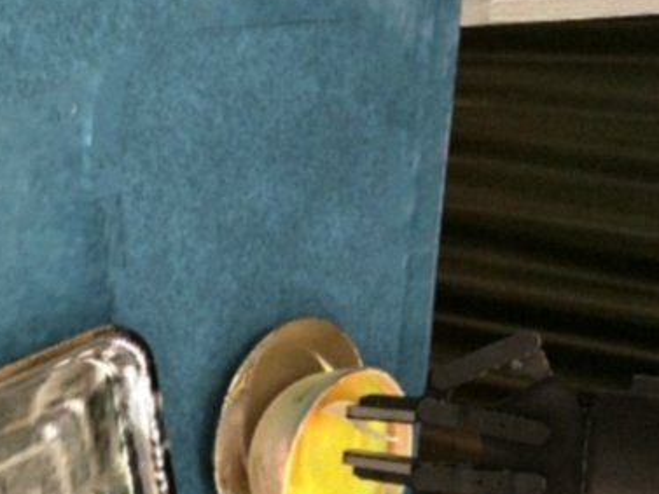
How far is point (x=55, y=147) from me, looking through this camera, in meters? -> 0.54 m.
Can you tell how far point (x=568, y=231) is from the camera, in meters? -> 0.92 m.
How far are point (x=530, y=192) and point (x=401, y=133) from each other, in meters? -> 0.22 m.
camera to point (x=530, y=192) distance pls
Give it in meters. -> 0.93 m.
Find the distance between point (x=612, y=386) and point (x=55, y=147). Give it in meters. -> 0.53 m.
